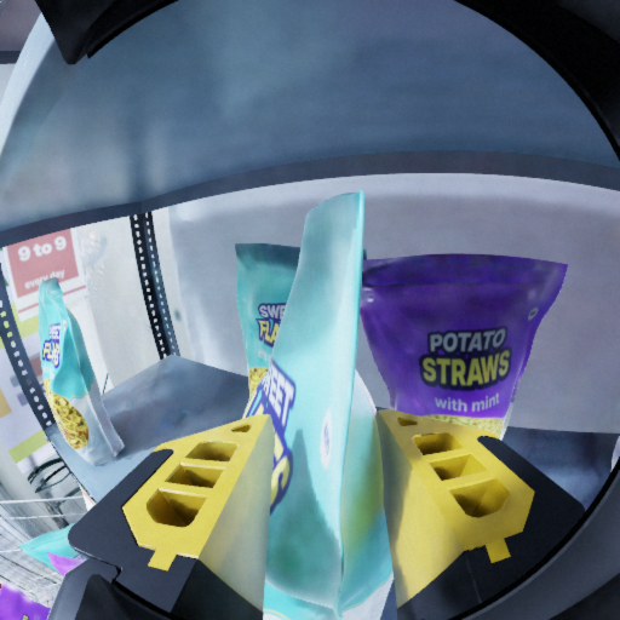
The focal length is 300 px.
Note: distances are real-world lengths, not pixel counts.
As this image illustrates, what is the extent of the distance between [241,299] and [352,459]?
0.363 metres

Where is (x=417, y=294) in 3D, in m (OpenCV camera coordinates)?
(0.092, -0.013, 0.250)

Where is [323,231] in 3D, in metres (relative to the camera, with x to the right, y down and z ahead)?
(0.004, -0.025, 0.093)

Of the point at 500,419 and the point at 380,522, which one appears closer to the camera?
the point at 380,522

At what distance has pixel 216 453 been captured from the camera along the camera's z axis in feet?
0.243

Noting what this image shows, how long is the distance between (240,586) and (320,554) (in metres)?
0.024

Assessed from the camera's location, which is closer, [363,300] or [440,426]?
[440,426]

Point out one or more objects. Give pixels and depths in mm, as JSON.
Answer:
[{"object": "teal snack bag", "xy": [78, 429], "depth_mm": 320}]

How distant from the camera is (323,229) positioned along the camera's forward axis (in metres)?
0.093

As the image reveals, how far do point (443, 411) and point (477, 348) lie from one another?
0.066 metres

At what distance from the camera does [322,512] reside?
0.063m

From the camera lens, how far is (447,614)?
0.028 metres

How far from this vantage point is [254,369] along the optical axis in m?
0.390

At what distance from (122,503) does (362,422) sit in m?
0.060

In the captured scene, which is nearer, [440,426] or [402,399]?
[440,426]

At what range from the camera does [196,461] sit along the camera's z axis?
6.1 centimetres

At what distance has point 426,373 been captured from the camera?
10.45 inches

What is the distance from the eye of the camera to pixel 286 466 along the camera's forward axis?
0.101 metres
